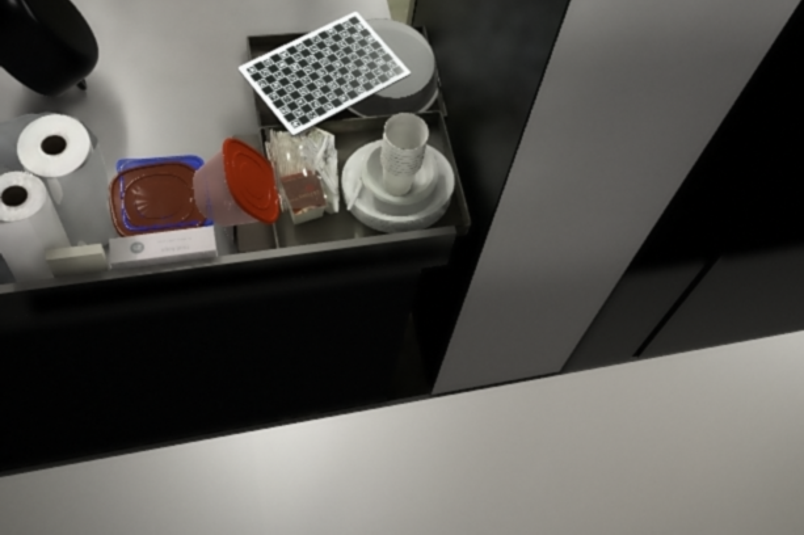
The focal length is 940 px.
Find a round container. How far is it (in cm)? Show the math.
Location: (206, 185)
Edges: (203, 164), (233, 225)
Size in the image = √((233 - 203)² + (225 - 164)²) = 68 px
True size ≈ 12.8 cm
Depth = focal length × true size / size in the image = 940 × 12.8 / 68 = 176.9 cm
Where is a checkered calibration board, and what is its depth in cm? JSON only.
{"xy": [306, 84], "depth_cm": 196.6}
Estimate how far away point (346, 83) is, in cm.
198.8
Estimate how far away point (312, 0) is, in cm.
221.2
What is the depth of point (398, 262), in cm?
192.2
